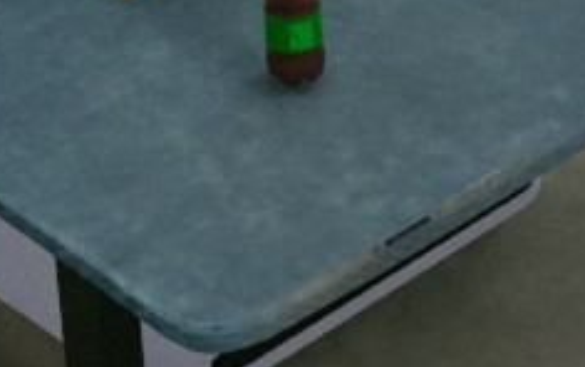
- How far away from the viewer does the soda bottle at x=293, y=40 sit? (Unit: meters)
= 4.00
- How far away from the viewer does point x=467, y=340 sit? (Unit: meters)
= 4.94
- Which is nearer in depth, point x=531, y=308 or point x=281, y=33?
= point x=281, y=33
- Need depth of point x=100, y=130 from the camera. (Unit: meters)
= 4.00
